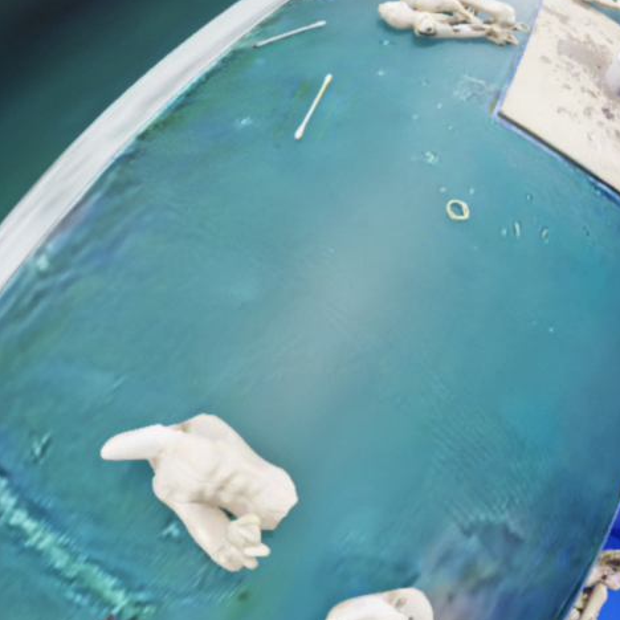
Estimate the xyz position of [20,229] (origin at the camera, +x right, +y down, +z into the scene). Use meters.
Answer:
(-0.184, -0.052, 0.236)

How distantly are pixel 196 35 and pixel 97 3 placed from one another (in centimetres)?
15.5

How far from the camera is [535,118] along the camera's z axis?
11.45 inches

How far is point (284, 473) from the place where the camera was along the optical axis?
0.188 metres

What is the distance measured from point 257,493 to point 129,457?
0.057 m

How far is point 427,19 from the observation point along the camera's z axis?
11.58 inches

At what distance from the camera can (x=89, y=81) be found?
294mm

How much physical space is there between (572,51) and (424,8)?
6.50 inches

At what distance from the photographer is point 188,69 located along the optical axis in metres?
0.289

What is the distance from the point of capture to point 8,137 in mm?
273

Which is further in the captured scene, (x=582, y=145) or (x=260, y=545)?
(x=582, y=145)

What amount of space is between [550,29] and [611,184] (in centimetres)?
20.0

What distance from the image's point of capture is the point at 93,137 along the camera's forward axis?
263 mm

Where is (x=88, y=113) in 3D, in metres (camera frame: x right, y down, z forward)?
(-0.166, -0.151, 0.282)

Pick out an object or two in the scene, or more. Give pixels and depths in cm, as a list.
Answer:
- stained beige board (553, 105): 29.9 cm
- cream figure torso (221, 465): 17.1 cm

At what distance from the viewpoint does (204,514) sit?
0.593 ft

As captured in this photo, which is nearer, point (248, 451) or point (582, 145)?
point (248, 451)
